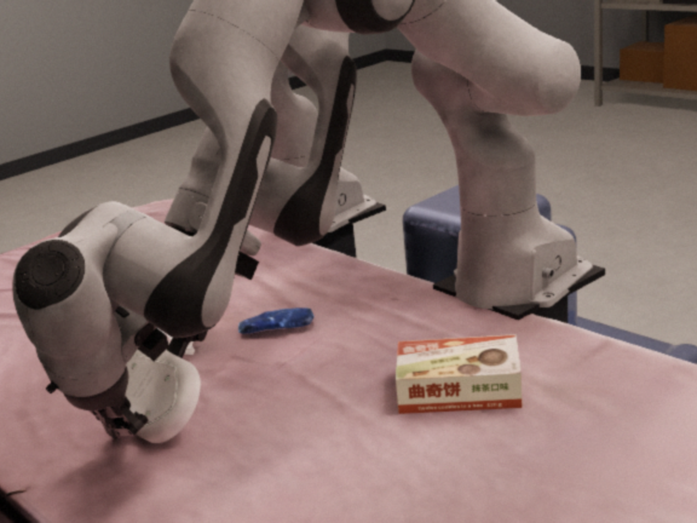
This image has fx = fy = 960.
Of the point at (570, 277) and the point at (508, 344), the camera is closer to the point at (508, 344).
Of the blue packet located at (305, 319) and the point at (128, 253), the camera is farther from the blue packet located at (305, 319).
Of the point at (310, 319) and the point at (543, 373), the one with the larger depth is the point at (310, 319).
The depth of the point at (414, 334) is 1.36 m.
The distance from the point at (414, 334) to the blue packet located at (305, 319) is 0.17 m.
